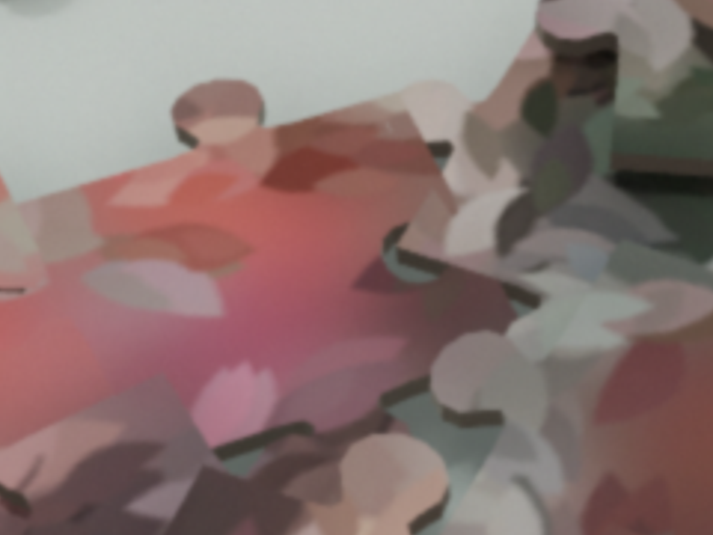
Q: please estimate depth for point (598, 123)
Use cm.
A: 17
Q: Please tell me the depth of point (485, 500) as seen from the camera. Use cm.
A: 14
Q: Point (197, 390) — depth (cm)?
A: 15
